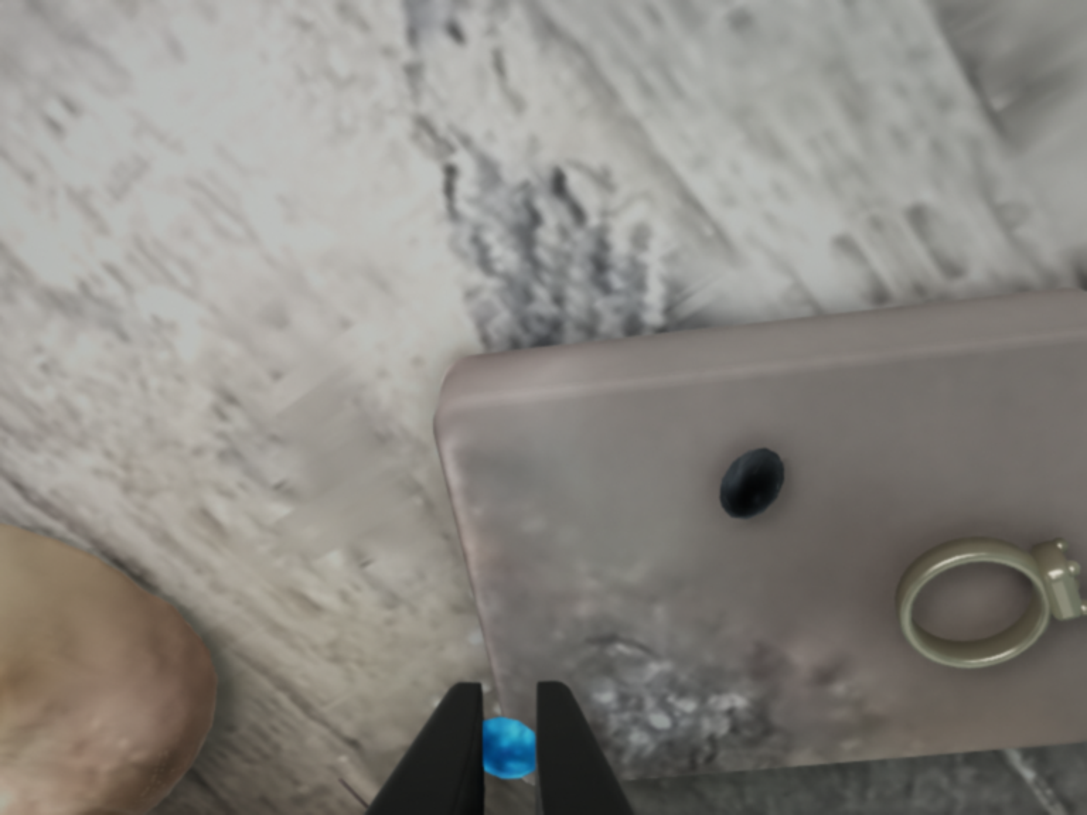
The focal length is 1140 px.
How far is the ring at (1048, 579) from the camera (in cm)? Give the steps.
True size ≈ 2.0 cm
Opposite edges: (897, 617), (1079, 581)
Size in pixels = √((1079 - 897)² + (617 - 581)²) = 186 px
Depth = focal length · true size / size in pixels = 1140 · 2.0 / 186 = 12.3 cm
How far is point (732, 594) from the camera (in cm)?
13.9
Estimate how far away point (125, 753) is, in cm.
14.5
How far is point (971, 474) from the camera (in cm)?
13.0
